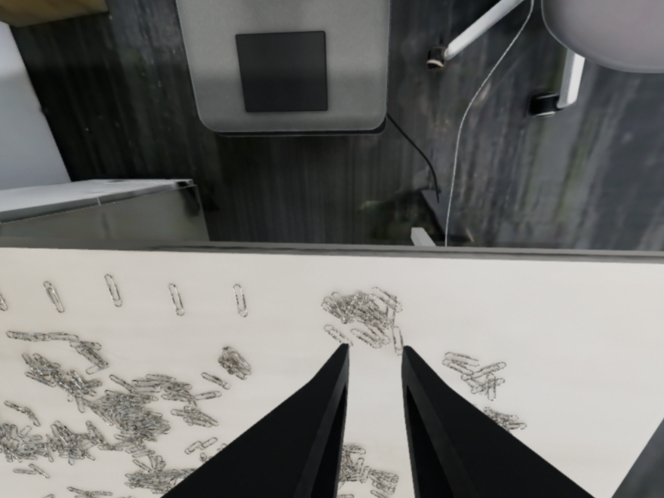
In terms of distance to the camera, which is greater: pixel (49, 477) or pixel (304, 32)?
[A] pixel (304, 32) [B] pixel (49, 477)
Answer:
[A]
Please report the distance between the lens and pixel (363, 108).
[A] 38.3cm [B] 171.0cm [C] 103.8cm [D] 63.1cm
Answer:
[D]
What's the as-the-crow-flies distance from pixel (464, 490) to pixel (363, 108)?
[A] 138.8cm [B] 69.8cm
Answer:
[B]
